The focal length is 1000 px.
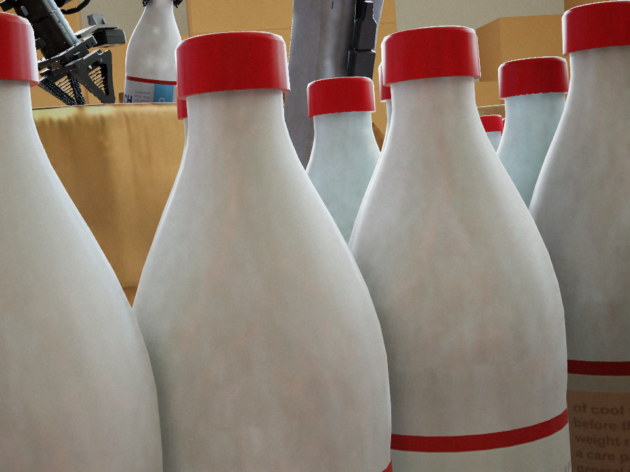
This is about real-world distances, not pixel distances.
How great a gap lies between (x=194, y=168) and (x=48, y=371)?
7.0cm

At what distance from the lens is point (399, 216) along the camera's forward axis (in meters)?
0.282

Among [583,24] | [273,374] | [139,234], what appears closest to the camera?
[273,374]

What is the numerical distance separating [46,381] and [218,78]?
8.7cm

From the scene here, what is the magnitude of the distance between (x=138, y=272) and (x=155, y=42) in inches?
8.58

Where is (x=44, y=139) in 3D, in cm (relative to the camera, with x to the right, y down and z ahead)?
(-22.7, -8.1, 83.7)

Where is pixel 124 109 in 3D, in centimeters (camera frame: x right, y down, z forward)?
(-16.8, -11.2, 88.0)

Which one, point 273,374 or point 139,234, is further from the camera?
point 139,234

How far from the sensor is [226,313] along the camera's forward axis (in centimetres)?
23.1

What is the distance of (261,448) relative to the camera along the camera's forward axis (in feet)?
0.753

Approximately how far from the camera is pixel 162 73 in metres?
0.922

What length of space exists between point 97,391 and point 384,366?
0.080 m

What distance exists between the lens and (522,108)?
16.09 inches

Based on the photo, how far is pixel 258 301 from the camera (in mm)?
232

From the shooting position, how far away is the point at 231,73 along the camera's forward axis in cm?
24.4

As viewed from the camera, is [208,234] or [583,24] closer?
[208,234]

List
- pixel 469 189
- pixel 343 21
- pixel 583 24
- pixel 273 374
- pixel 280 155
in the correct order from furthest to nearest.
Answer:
pixel 343 21 → pixel 583 24 → pixel 469 189 → pixel 280 155 → pixel 273 374

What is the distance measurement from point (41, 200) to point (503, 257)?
12.8 cm

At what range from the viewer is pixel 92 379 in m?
0.205

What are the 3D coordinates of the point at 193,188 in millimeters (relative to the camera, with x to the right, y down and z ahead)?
(-30, -12, 246)

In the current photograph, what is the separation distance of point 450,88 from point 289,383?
0.106 m

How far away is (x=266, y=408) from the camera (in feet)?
0.752

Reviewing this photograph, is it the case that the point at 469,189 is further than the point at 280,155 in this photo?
Yes
